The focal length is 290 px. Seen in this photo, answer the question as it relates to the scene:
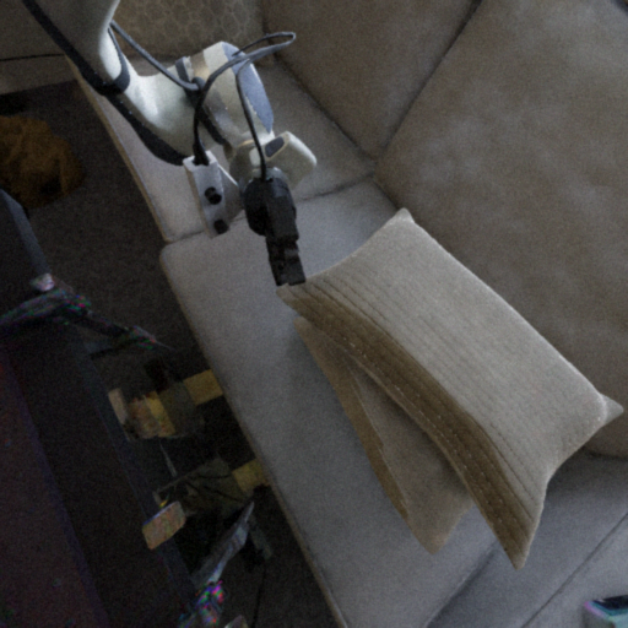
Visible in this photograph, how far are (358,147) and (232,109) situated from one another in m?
0.62

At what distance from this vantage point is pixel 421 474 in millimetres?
412

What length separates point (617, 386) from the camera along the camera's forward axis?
54.0 centimetres

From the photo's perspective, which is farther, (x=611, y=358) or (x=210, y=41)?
(x=210, y=41)

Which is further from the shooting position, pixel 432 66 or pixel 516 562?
pixel 432 66

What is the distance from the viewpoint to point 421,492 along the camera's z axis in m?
0.41

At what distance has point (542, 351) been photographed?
365mm

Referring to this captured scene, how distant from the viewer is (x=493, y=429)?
303mm

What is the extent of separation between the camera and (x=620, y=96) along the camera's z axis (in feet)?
1.49

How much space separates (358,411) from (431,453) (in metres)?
0.12

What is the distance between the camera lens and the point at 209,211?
41.3cm

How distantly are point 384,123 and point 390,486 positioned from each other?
85.0cm

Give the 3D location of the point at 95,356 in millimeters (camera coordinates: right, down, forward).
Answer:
(-233, 45, 308)

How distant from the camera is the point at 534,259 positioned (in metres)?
0.58

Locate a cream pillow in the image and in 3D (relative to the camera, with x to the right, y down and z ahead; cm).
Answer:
(453, 371), at (16.0, 6.6, 33.1)

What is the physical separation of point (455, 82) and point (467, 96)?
45 mm

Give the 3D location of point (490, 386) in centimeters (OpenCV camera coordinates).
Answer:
(20.0, 8.3, 32.7)

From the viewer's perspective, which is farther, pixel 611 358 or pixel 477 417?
pixel 611 358
